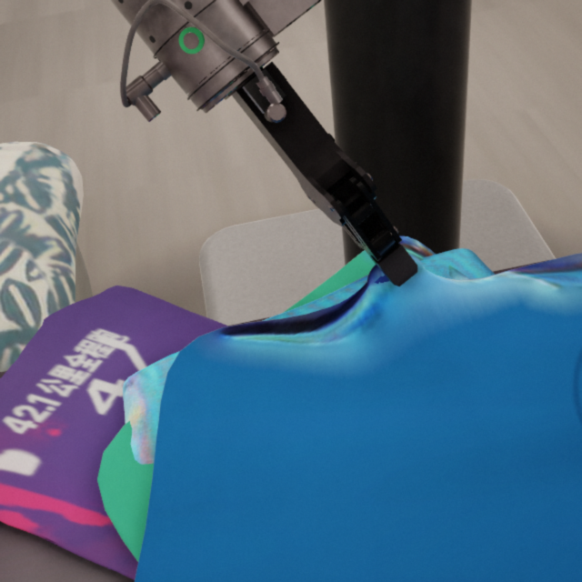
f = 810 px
Q: From the camera's point of view, is point <386, 82> or point <301, 518> farther away?
A: Point <386, 82>.
Q: Point <120, 415> — depth? In inches, please.
A: 19.9 inches.
Q: which one is more distant point <577, 290> or point <256, 546>
A: Point <577, 290>.
Q: distance camera point <387, 468>
In inches, please.
A: 16.4 inches.
Q: How far does point <556, 380> lie from the point of view of this shot? In inches, please.
A: 17.6 inches.
Q: How far is point <556, 380> from point <120, 415>? In inches, please.
A: 10.3 inches.
